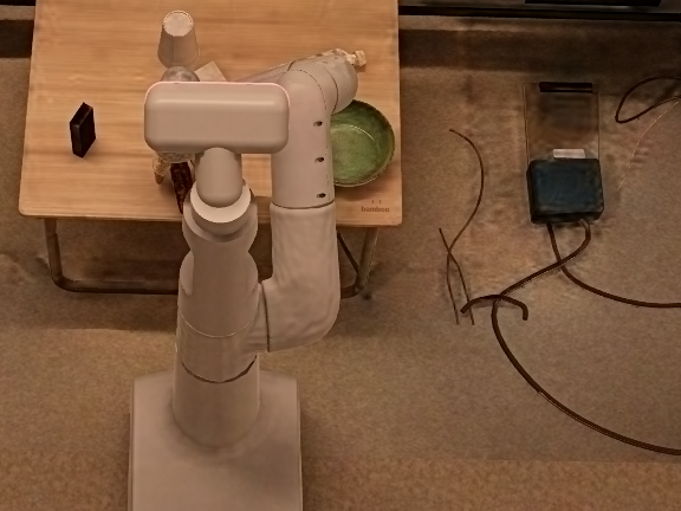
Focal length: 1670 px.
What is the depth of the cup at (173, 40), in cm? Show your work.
True span ≈ 7.7 cm
Edges: (159, 40), (195, 40)
Span in pixels = 195 - 159 = 36 px
Depth = focal length × true span / span in pixels = 1670 × 7.7 / 36 = 357.2 cm
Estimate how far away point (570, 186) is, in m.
3.956
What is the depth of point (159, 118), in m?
2.501
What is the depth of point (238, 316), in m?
2.847
